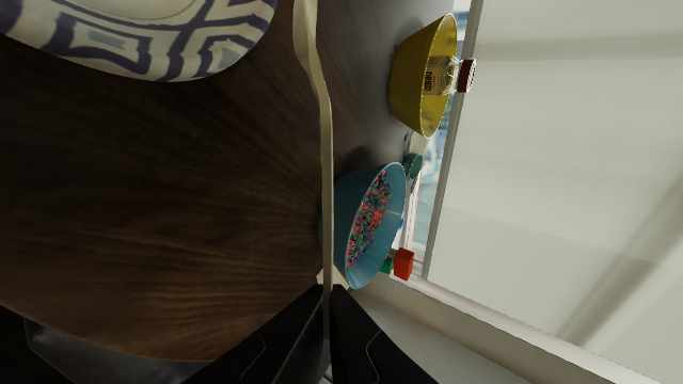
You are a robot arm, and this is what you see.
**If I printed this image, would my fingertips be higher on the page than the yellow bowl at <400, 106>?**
no

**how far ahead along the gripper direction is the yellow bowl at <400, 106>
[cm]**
30.4 cm

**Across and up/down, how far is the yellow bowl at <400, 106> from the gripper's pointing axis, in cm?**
right: 9.4 cm, up: 9.0 cm

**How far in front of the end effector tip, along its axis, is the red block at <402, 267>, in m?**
0.326 m

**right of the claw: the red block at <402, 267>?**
yes

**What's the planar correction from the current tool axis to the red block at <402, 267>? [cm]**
right: 12.3 cm, down: 20.2 cm

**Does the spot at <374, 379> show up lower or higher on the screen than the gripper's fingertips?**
lower

